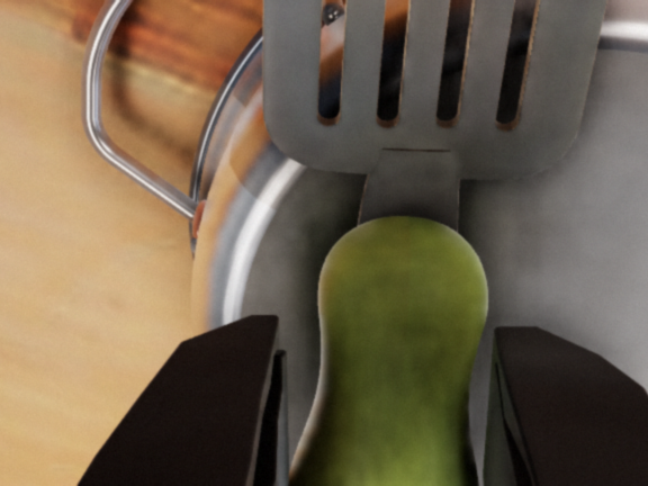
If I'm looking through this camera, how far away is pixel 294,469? 0.120 m
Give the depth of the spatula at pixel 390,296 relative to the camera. 0.102 m
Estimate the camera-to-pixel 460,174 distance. 0.111 m
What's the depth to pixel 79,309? 0.165 m
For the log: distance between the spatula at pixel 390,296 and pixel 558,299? 0.032 m
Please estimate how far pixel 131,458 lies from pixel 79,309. 0.080 m
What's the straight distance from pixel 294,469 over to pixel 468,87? 0.049 m
